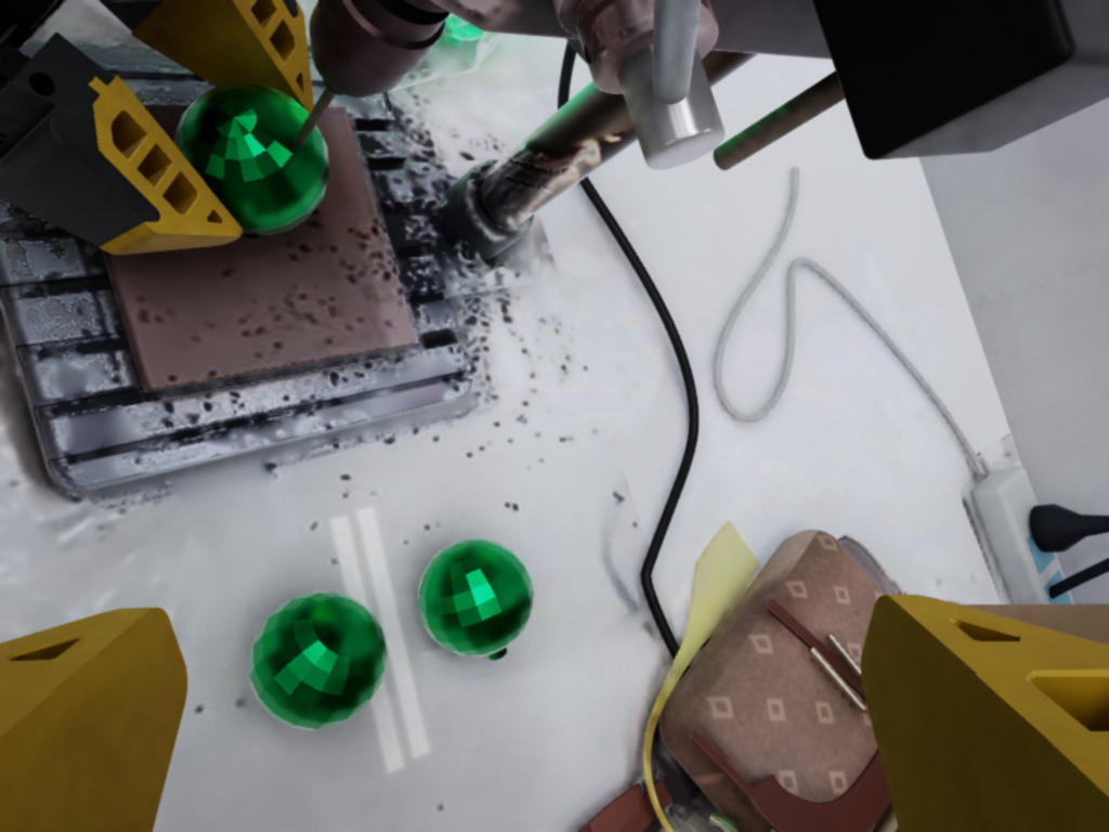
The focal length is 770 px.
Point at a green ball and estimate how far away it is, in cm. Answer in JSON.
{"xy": [298, 675], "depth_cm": 27.4}
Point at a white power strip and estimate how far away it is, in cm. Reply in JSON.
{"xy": [1025, 536], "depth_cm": 63.9}
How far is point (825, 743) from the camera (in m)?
0.40
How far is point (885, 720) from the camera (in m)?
0.09
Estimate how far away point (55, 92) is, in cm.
20.2
